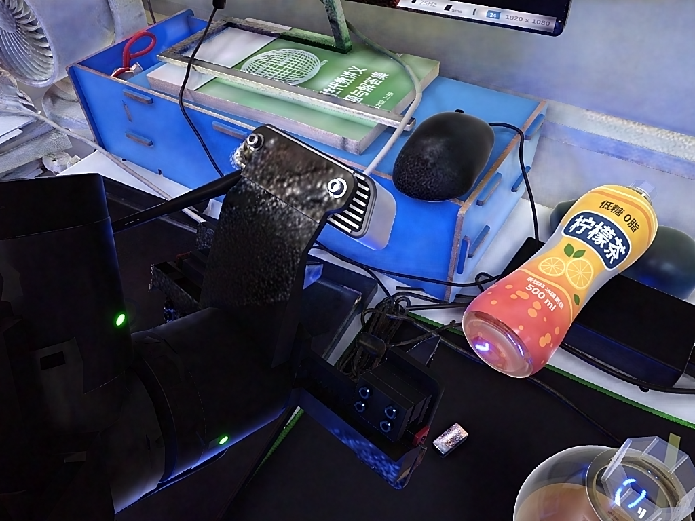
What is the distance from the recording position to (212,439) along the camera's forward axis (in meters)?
0.197

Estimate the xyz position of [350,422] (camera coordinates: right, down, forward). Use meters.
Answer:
(0.001, 0.067, 0.222)

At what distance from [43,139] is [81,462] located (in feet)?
2.302

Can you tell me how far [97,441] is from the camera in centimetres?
14.3

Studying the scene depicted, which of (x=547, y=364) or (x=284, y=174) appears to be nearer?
(x=284, y=174)

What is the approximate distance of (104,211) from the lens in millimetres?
163

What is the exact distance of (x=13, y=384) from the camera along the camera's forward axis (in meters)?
0.131

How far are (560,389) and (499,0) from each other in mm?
309

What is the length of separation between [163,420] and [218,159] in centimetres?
41.0

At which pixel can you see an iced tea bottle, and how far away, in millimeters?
(550,299), 384 millimeters

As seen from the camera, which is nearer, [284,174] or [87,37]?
[284,174]

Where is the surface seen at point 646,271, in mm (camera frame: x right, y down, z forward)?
(269, 9, 480)

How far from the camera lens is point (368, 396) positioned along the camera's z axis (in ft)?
0.683

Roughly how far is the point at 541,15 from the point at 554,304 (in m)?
0.217

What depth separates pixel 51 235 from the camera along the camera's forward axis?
0.143 metres

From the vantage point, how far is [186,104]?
53.3 cm

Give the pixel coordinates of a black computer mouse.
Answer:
(447, 166)

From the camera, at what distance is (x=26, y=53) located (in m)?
0.702

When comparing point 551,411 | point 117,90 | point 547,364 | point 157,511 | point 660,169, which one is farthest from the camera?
point 117,90
